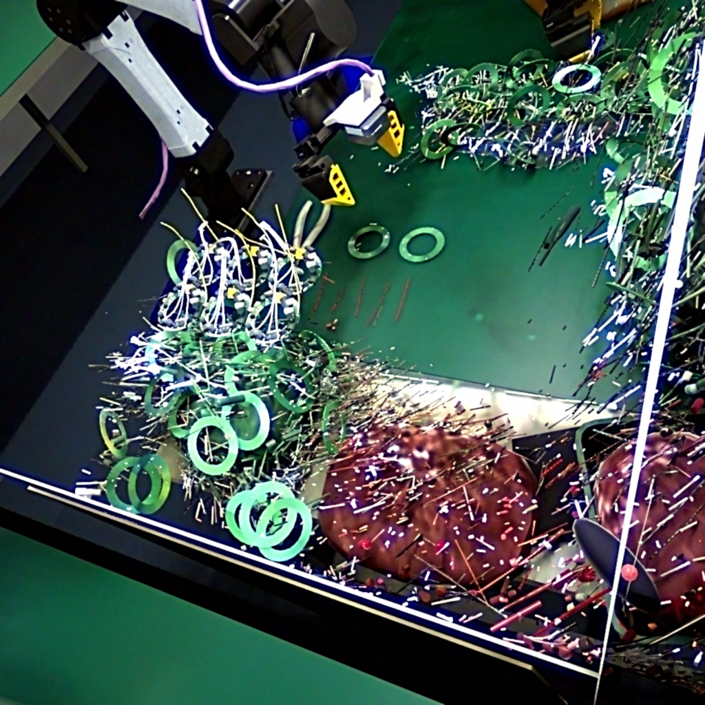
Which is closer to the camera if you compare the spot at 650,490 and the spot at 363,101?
The spot at 650,490.
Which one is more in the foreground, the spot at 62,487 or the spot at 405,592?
The spot at 405,592.
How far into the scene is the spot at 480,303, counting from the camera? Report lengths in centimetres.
~77.2 cm.
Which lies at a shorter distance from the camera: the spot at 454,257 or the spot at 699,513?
The spot at 699,513.
